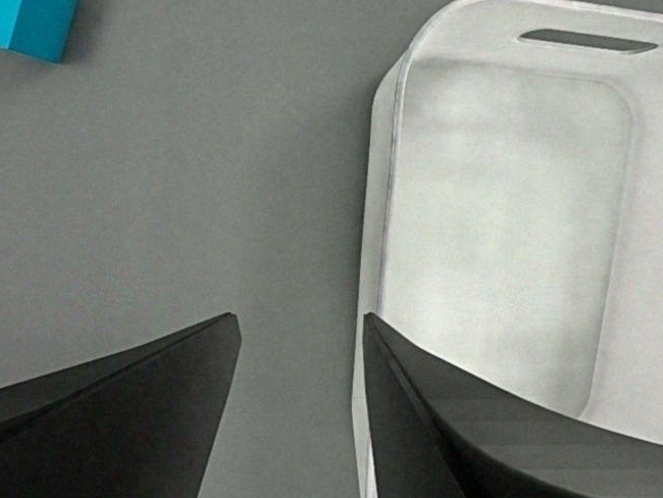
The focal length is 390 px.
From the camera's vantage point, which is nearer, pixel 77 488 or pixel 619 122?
pixel 77 488

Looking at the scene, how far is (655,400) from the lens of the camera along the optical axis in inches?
10.28

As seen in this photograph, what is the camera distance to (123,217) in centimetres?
23.2

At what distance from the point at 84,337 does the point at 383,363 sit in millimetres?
245

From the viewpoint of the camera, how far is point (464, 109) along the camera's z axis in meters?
0.231

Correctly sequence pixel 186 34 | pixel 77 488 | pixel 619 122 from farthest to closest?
pixel 619 122 > pixel 186 34 > pixel 77 488

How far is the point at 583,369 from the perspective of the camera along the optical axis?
301 millimetres

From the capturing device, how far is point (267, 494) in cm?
30.2

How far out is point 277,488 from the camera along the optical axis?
302 mm

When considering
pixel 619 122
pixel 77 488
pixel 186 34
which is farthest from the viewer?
pixel 619 122

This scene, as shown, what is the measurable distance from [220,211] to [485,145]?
17.3 cm

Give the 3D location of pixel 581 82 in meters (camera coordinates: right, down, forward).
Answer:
(0.166, -0.112, 0.234)

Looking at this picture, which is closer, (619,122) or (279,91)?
(279,91)

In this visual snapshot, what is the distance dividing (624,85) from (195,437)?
0.986 feet

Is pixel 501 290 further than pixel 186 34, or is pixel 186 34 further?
pixel 501 290

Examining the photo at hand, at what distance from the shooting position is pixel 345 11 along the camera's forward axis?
0.208 meters

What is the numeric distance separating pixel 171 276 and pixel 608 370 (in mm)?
309

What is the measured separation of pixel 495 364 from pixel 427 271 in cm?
8.9

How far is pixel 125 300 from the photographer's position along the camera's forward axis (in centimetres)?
24.8

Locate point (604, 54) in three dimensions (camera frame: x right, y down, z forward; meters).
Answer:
(0.146, -0.105, 0.186)

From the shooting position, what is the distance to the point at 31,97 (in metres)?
0.206

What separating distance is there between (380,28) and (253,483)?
1.027ft

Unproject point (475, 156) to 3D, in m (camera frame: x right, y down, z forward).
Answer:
(0.095, -0.064, 0.242)
